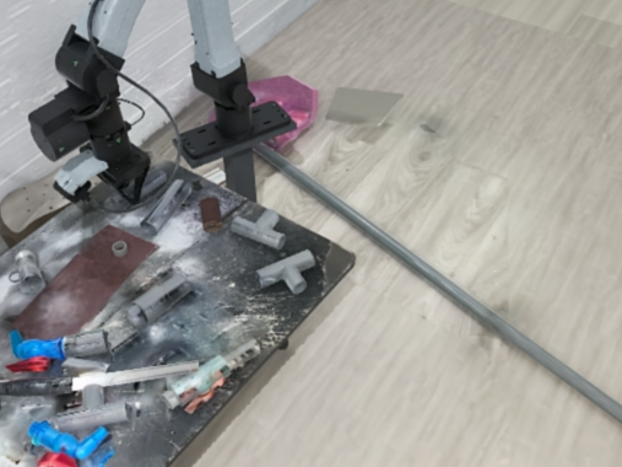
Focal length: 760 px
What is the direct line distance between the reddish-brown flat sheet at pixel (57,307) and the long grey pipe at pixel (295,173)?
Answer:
680 mm.
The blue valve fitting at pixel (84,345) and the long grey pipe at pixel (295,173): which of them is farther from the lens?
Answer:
The long grey pipe.
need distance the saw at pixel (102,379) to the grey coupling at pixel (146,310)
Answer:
114 mm.
